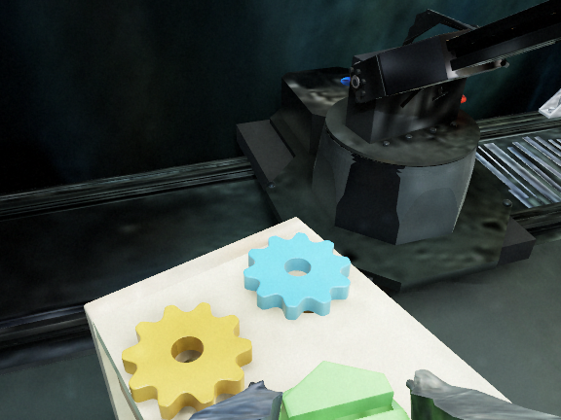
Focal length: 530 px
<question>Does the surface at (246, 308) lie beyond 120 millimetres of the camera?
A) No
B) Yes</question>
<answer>B)</answer>
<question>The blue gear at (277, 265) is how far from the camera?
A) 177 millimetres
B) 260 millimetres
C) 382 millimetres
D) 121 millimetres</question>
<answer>B)</answer>
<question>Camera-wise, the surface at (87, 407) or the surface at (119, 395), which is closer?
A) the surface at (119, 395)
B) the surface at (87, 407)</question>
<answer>A)</answer>
